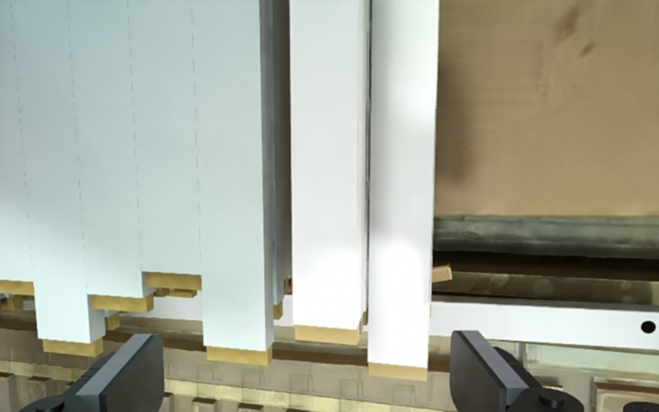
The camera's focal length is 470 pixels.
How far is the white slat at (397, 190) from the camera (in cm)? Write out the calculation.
Physical span ~ 2.2 cm
Edge pixels: (369, 190), (432, 190)
Span in the image = 432 - 369 = 63 px
Depth = focal length * physical span / span in the image = 470 * 2.2 / 63 = 16.4 cm
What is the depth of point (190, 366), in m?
0.454
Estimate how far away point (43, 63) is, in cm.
17.5
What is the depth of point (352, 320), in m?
0.161
